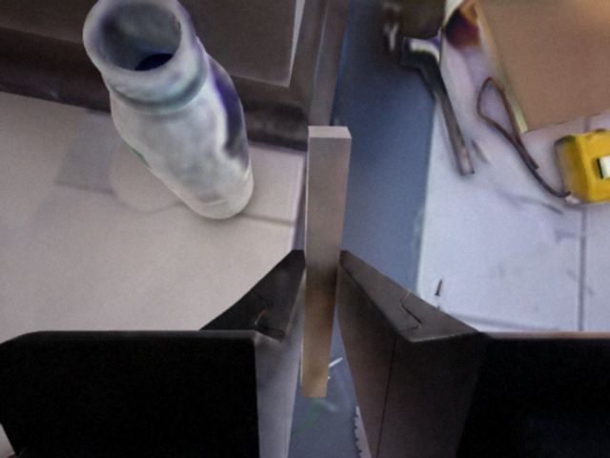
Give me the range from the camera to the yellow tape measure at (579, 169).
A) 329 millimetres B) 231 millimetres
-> A
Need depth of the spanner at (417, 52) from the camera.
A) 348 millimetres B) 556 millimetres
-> A
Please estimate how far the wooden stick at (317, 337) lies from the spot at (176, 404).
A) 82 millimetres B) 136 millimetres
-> A
